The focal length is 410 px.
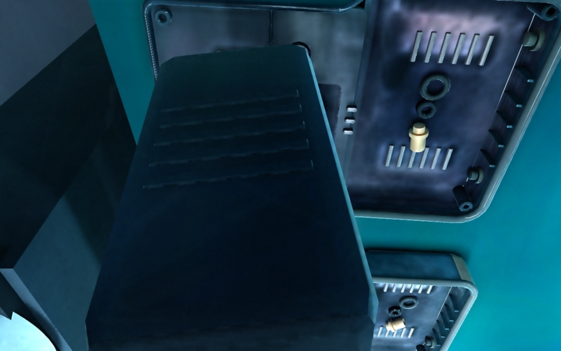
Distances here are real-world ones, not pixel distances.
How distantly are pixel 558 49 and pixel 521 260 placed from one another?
0.145 metres

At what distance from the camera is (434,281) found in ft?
0.701

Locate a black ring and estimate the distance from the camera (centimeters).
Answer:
(438, 95), 16.0 centimeters

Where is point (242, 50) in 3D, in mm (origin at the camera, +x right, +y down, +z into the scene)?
(-7, -22, 72)

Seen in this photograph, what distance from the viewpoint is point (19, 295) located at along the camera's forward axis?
0.279 meters

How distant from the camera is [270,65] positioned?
0.067 metres

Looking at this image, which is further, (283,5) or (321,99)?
(283,5)

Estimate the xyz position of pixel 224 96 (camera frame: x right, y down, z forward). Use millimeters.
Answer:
(-8, -12, 60)

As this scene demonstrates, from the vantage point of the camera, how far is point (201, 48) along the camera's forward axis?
142 millimetres

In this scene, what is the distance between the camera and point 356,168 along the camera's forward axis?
0.617ft

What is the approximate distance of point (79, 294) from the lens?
0.337 meters

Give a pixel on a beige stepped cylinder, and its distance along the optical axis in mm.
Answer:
[417,132], 168 mm

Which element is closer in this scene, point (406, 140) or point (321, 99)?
point (321, 99)

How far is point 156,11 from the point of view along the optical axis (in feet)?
0.436

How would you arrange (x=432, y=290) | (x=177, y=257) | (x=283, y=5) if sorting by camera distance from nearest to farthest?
(x=177, y=257)
(x=283, y=5)
(x=432, y=290)

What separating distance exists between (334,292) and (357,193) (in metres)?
0.161

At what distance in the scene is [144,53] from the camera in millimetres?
166

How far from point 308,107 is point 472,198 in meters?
0.155

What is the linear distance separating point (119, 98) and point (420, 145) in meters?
0.363
